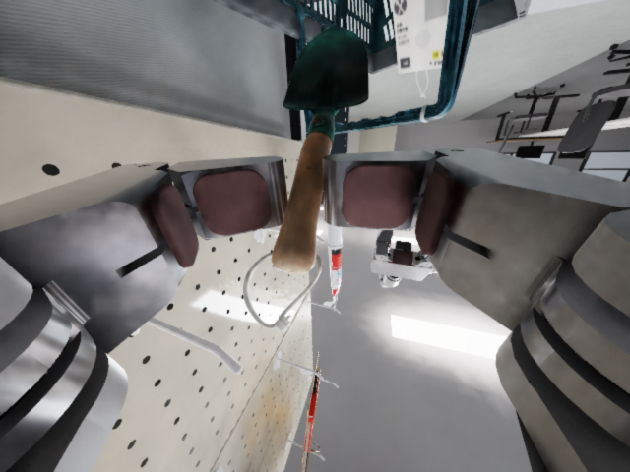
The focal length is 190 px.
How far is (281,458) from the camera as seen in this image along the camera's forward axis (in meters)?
0.477

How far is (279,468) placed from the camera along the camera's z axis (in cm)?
47.1

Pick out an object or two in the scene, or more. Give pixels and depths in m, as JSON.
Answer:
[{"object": "glue tube", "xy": [334, 273], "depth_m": 0.454}, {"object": "trowel", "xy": [320, 88], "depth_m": 0.151}]

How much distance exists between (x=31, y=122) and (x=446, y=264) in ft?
0.641

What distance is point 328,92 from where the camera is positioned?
150mm

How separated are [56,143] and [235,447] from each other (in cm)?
41.1

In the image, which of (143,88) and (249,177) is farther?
(143,88)

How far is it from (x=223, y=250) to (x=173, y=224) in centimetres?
17.2

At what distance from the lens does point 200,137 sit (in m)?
0.183

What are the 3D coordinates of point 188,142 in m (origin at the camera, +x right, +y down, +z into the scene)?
(-0.113, -0.084, 0.172)

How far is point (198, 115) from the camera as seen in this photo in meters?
0.217

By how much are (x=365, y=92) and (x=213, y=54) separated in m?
0.213

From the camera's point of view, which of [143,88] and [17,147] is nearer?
[17,147]

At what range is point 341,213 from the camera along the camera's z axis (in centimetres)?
9.8

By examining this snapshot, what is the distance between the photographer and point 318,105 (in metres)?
0.145

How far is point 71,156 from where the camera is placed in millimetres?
107

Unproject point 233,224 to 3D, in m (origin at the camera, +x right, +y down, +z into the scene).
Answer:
(-0.039, -0.005, 0.093)

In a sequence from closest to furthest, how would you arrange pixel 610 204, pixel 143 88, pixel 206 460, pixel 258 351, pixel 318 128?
pixel 610 204
pixel 318 128
pixel 143 88
pixel 206 460
pixel 258 351
